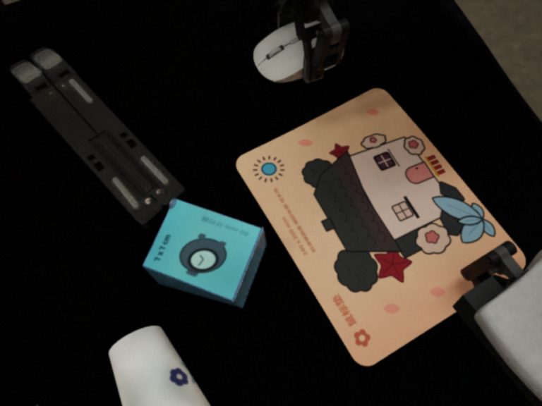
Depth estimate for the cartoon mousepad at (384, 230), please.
~49.2 cm.
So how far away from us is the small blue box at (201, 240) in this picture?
~42.6 cm.
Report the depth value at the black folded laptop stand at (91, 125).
~53.9 cm.
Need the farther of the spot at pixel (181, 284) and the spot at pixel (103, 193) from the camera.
The spot at pixel (103, 193).
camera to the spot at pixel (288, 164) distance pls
~52.7 cm.
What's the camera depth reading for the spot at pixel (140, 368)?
~38.5 cm.
